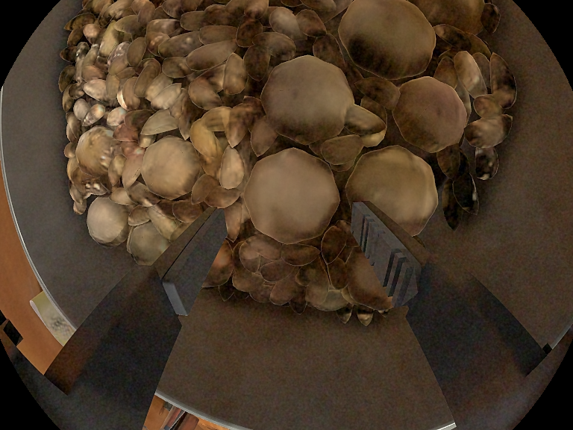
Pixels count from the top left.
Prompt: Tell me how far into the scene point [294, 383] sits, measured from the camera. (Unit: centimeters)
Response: 9.7 cm

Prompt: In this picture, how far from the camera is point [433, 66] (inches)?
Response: 2.8 in

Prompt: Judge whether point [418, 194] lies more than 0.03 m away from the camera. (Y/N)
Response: Y

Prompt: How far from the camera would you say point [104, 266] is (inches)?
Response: 5.5 in

